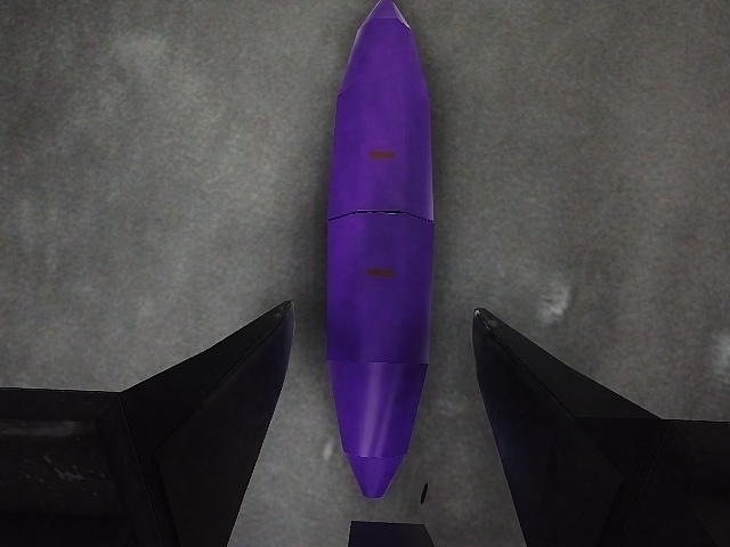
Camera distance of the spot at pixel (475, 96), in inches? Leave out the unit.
6.7
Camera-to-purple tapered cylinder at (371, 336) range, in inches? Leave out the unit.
5.0
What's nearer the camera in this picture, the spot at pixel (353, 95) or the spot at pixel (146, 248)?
spot at pixel (353, 95)
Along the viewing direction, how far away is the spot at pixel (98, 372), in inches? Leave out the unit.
6.3
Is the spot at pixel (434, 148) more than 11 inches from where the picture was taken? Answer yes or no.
no
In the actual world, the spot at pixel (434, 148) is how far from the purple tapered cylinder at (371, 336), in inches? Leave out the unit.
3.2
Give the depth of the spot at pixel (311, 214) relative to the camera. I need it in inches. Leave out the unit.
6.5
